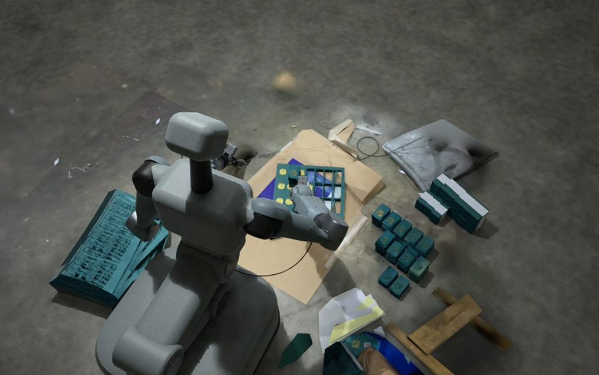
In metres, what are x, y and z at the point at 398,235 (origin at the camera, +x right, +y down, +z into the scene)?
(0.453, 0.219, 2.463)

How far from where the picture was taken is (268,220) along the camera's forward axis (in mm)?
1686

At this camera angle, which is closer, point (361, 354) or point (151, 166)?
point (151, 166)

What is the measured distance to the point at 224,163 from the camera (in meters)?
2.349

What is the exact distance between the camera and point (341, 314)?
2.304 m

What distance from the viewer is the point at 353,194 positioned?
268.2 centimetres

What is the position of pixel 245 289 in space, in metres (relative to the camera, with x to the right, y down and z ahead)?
(-0.209, 0.396, 2.091)

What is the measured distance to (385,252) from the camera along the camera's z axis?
2.461m

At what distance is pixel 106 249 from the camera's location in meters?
2.330

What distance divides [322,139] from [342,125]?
15.4 cm

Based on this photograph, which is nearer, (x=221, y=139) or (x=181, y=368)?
(x=221, y=139)

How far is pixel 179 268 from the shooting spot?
1.909m

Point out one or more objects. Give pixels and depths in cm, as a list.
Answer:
- dark teal block [441, 210]: 254.9 cm
- brown wooden plank [461, 316]: 226.2 cm
- gray plastic sheet [457, 158]: 278.2 cm

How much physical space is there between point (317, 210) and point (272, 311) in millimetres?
427

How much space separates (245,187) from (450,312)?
43.85 inches

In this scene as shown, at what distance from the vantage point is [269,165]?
279.4cm

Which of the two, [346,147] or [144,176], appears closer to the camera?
[144,176]

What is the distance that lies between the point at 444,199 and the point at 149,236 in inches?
54.28
